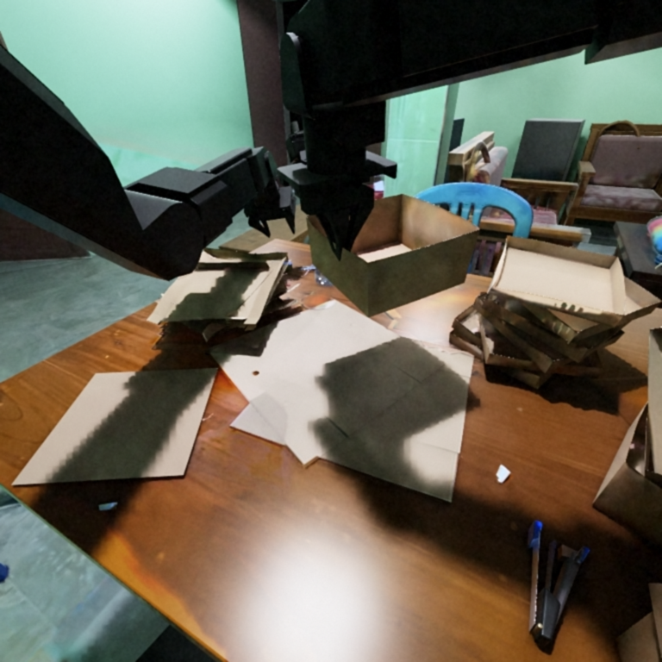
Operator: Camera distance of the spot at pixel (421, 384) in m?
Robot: 0.522
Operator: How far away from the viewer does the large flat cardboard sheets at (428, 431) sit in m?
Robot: 0.450
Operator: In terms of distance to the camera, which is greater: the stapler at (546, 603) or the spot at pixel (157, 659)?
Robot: spot at pixel (157, 659)
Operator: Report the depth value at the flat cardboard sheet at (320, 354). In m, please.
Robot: 0.589
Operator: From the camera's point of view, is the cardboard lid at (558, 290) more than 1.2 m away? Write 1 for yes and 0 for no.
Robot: 0
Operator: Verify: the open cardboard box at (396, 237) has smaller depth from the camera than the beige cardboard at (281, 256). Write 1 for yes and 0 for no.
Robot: 1
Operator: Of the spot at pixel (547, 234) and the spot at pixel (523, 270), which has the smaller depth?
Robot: spot at pixel (523, 270)
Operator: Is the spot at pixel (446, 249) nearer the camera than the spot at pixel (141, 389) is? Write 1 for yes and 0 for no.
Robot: 1
